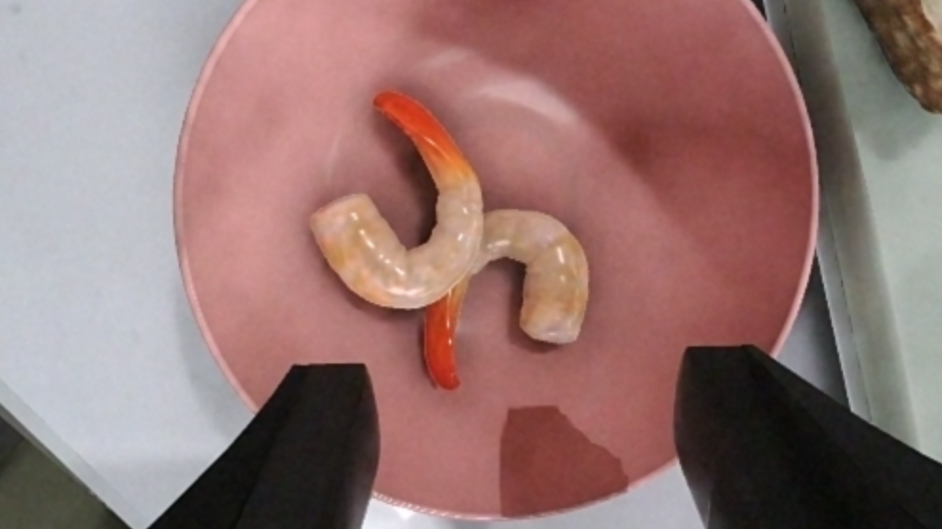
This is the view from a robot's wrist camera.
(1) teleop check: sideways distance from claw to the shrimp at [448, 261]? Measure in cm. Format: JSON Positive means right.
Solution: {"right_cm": -1.7}
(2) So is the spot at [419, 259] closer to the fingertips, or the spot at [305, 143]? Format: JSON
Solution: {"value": "spot at [419, 259]"}
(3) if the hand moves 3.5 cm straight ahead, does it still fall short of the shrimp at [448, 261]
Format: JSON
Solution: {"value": true}
